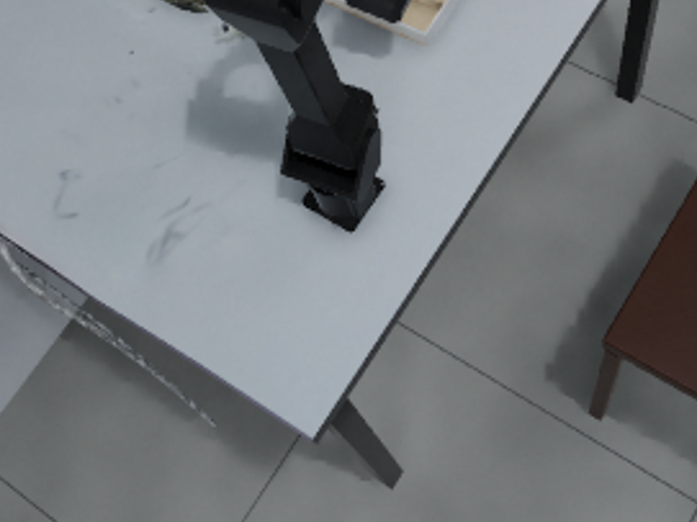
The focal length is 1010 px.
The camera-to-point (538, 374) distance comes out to 170 cm.
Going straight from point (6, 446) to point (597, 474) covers 102 cm.
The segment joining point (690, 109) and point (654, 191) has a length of 18 cm.
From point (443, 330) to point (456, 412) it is 14 cm.
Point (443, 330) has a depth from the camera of 175 cm.
